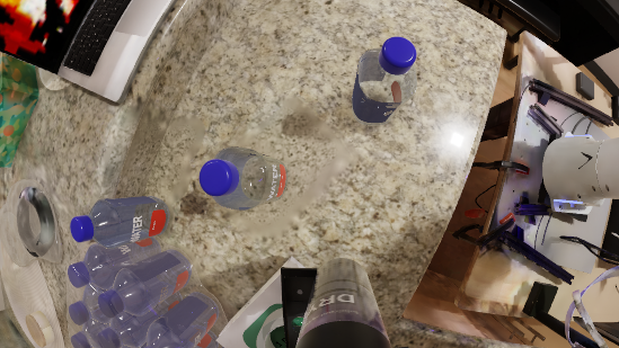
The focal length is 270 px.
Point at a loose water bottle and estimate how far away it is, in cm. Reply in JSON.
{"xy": [255, 187], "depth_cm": 23.6}
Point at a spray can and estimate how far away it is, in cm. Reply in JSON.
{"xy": [343, 295], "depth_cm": 14.7}
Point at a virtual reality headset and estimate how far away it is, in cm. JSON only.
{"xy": [584, 314], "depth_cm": 29.4}
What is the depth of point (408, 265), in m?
0.38
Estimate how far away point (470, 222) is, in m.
1.24
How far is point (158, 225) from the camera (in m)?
0.33
